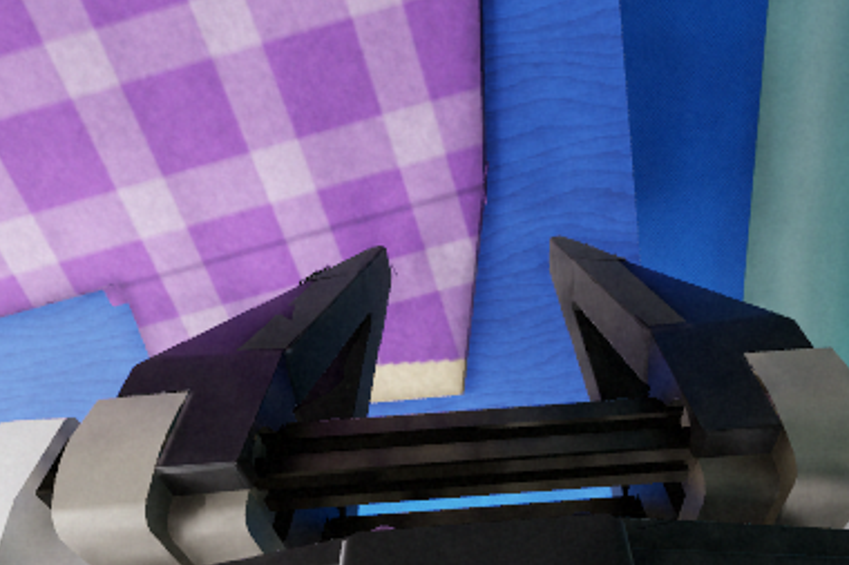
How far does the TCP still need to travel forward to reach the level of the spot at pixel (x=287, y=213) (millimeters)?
14 millimeters
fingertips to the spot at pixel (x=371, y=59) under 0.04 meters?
no
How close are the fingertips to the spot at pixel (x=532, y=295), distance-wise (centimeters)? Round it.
3 centimeters
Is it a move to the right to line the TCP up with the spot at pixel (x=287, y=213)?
no
